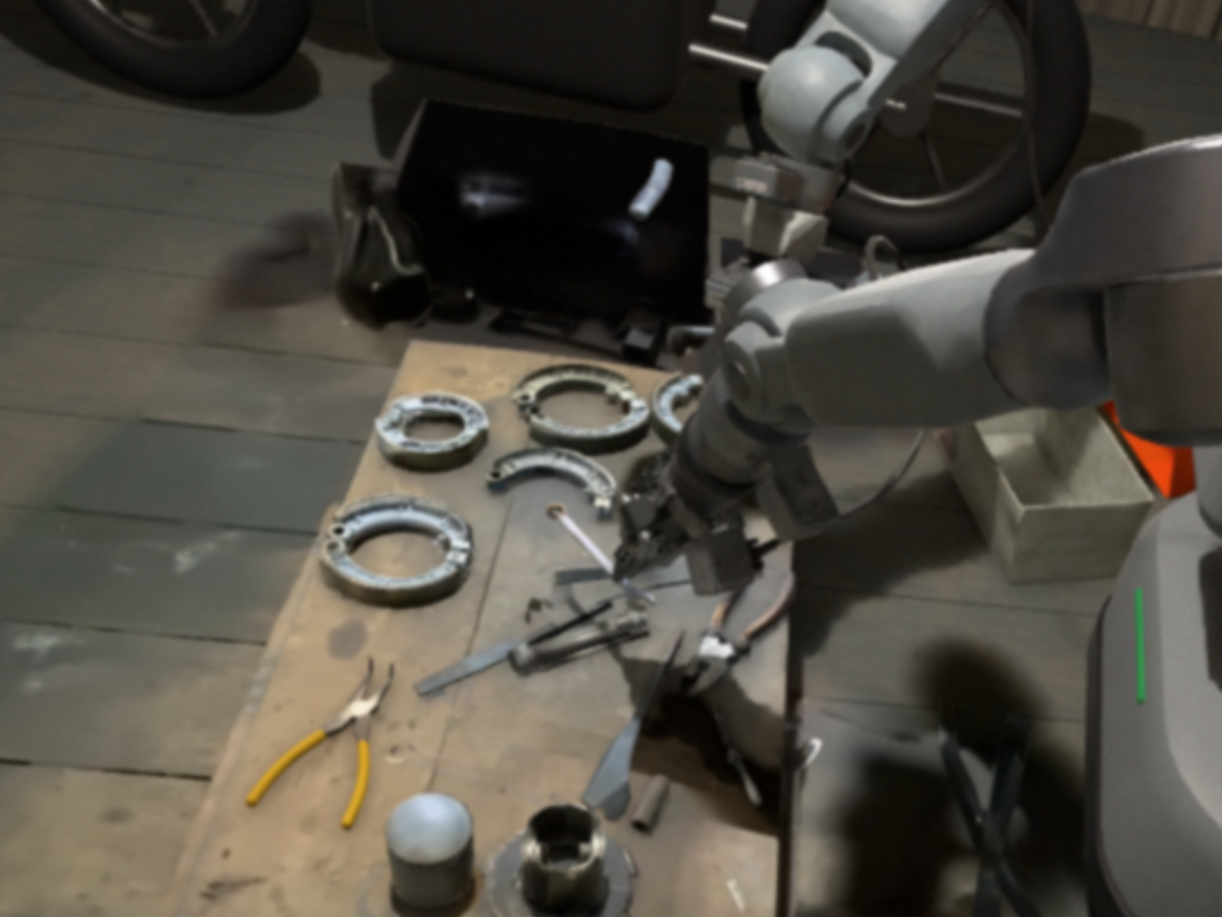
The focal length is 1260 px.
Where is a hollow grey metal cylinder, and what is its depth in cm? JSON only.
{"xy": [558, 857], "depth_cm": 91.9}
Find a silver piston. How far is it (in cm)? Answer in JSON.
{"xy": [430, 873], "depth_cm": 85.8}
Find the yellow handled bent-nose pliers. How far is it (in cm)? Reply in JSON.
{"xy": [342, 722], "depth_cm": 98.5}
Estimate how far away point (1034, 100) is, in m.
1.993
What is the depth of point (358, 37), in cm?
262.6
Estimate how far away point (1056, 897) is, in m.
1.256
